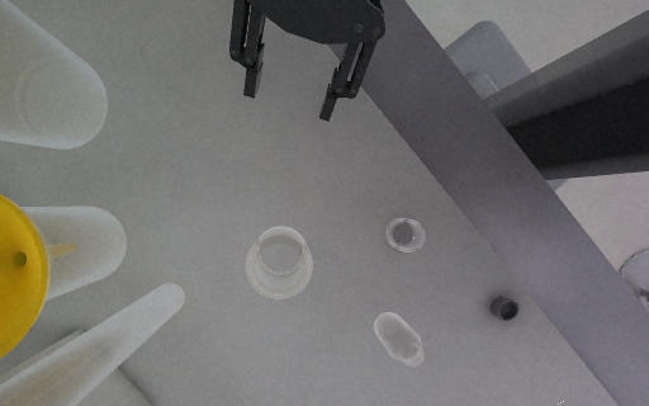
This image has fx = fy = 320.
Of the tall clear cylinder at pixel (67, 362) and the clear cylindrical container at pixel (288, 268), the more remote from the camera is the clear cylindrical container.
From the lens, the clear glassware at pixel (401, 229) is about 31.4 centimeters away.
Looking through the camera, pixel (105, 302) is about 32.0 centimeters away.
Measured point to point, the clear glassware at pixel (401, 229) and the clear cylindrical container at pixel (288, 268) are 12.3 centimeters apart.
